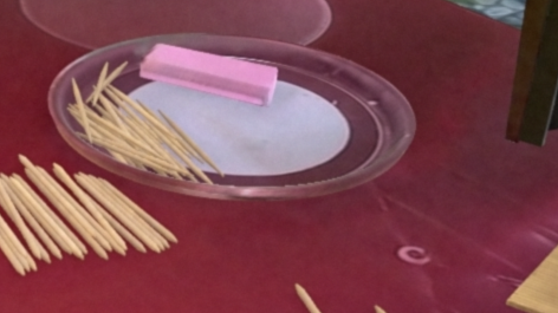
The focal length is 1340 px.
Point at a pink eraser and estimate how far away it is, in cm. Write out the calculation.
Pixel: (164, 60)
Opposite edges: (143, 56), (274, 88)
Span in the image = √((274 - 143)² + (88 - 56)²) = 135 px
Real span ≈ 6.0 cm
Depth = focal length · real span / span in the image = 1340 · 6.0 / 135 = 59.6 cm
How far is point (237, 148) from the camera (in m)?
0.527
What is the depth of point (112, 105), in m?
0.549
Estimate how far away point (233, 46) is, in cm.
60.6
